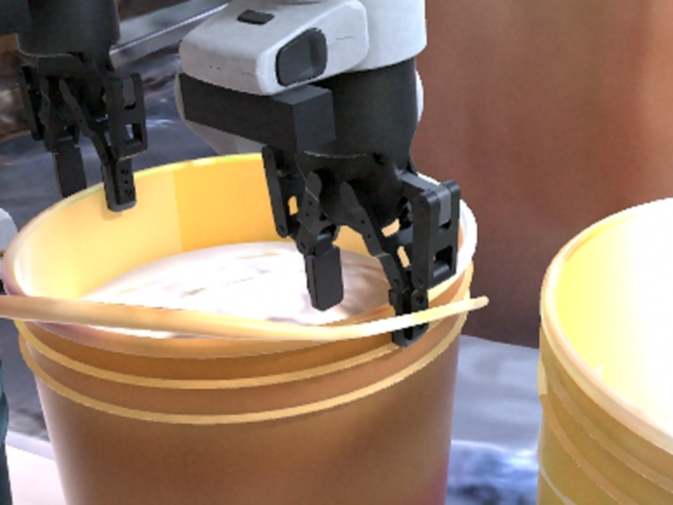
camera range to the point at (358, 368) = 62 cm.
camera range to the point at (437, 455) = 72 cm.
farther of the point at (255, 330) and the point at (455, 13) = The point at (455, 13).
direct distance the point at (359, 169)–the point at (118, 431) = 21 cm.
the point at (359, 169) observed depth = 59 cm.
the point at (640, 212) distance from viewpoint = 68 cm.
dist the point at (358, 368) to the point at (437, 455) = 14 cm.
